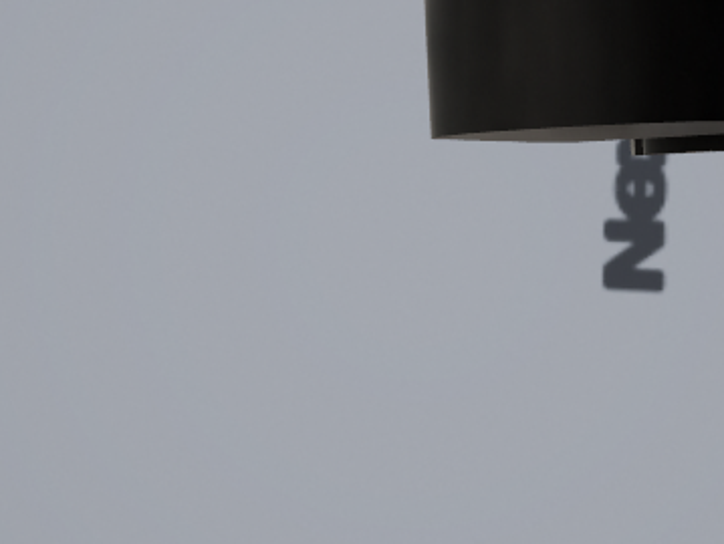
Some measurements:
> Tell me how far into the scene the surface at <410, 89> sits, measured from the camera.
144 mm
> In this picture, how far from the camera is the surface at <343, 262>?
150 mm
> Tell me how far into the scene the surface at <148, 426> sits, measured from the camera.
166 mm
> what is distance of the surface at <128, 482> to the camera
168 mm
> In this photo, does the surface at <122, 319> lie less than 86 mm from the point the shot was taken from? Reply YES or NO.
NO
